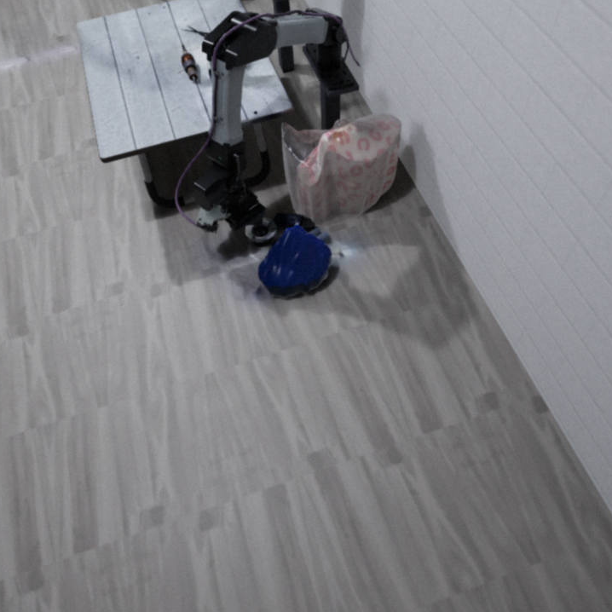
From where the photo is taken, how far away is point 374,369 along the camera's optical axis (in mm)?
1272

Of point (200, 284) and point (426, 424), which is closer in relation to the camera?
point (426, 424)

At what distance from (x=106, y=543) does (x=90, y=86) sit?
1.11 m

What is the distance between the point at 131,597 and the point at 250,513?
26.9cm

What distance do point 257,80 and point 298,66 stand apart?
0.57 metres

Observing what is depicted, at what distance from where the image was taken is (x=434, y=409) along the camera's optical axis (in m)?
1.21

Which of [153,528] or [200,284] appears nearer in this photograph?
[153,528]

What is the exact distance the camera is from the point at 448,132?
4.195 ft

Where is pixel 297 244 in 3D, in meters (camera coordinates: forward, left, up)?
(1.343, 0.020, 0.152)

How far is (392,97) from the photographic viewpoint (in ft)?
5.07

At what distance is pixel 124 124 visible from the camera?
132.7 cm

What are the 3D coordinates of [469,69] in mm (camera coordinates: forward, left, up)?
(1113, -332, 482)

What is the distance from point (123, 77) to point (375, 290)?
86.2 centimetres

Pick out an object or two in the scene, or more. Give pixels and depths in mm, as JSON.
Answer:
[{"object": "clear plastic bag", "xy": [343, 178], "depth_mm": 1336}, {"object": "blue plastic bag", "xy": [290, 271], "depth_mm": 1340}]

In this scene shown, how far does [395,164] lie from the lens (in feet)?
4.80

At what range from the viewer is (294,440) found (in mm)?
1193

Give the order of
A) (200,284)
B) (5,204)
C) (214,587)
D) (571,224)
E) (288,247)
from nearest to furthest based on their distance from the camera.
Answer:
(571,224) → (214,587) → (288,247) → (200,284) → (5,204)

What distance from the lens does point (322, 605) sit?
3.355 feet
